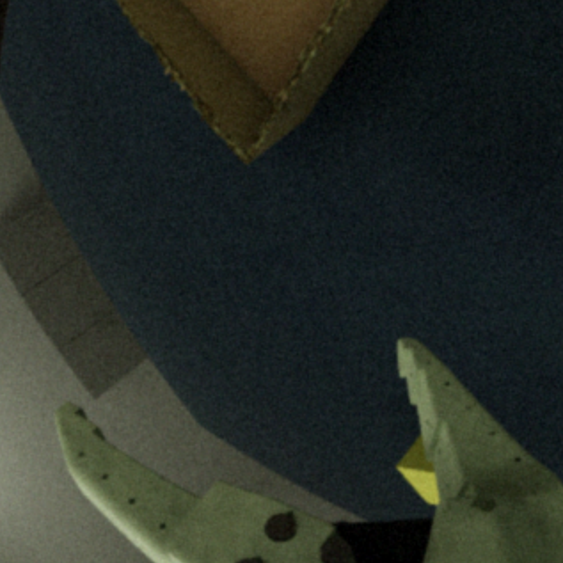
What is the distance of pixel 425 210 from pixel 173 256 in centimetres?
30.0

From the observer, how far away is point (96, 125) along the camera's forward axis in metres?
0.401

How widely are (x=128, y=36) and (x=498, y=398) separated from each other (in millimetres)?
318

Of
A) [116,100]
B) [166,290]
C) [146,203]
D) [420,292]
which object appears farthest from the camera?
[166,290]

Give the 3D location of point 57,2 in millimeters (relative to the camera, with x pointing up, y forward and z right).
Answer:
(231, 324, -200)

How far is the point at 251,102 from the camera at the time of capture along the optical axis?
0.667 feet

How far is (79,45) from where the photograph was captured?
337 millimetres

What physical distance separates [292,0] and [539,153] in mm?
110

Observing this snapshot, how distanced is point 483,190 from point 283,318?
0.688 ft

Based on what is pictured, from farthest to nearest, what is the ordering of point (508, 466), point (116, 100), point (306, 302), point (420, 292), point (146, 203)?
point (146, 203)
point (116, 100)
point (306, 302)
point (420, 292)
point (508, 466)

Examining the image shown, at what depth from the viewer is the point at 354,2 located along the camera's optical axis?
0.393 ft

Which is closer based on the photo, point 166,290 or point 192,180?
point 192,180

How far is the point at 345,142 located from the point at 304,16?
0.059 metres

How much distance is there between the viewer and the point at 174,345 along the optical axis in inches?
25.80

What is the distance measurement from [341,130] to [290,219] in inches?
3.08

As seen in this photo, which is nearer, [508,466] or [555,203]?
[508,466]

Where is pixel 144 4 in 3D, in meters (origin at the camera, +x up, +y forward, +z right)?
(0.136, 0.201, -0.072)

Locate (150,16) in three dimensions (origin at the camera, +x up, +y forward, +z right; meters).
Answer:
(0.127, 0.200, -0.067)

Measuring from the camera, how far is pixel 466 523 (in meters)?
0.068

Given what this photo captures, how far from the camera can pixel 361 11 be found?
13.1 centimetres

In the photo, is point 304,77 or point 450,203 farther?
point 450,203

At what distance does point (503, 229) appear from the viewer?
167mm

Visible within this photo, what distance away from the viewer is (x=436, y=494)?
0.260m
